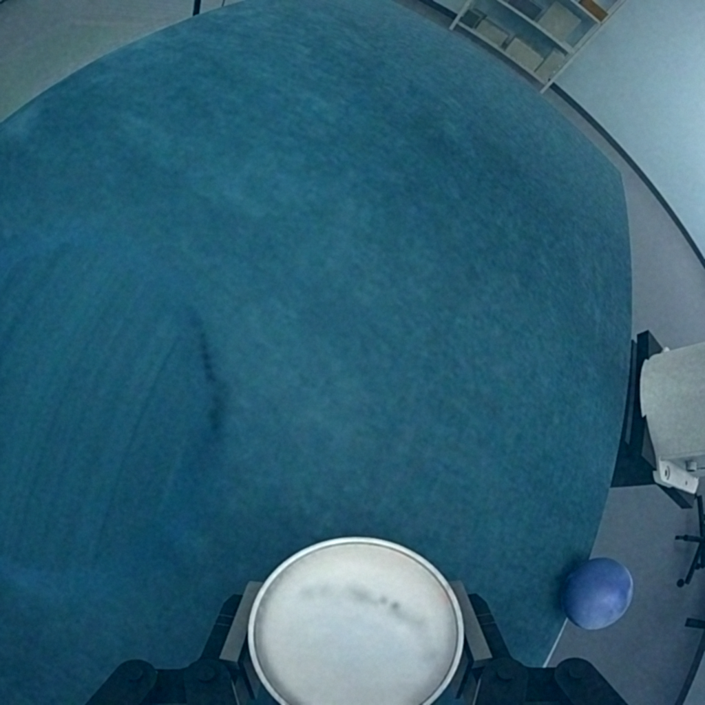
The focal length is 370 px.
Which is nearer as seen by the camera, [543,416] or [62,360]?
[62,360]

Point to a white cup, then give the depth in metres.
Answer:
(344, 629), 0.071 metres

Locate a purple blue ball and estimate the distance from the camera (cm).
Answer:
(587,593), 19.1 cm

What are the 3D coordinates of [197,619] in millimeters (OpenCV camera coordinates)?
(-85, 147, 150)

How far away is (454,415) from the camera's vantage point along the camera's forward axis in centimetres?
24.1

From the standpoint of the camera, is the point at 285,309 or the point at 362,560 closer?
the point at 362,560

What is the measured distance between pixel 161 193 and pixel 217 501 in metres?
0.20

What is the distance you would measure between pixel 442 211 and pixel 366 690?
1.051 feet

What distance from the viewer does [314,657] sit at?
66mm

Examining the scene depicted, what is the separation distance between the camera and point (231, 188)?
0.23m

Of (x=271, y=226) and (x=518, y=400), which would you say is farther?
(x=518, y=400)

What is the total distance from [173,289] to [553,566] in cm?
34.9

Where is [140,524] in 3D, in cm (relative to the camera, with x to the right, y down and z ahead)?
(-11.3, 9.2, 15.8)

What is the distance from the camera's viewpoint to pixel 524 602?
21.6 centimetres

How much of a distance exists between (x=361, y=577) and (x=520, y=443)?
0.701 feet

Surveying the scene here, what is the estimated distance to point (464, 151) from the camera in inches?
13.51

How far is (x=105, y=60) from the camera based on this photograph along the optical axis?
0.758 ft

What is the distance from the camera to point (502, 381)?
0.26m

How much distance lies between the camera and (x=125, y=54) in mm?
241
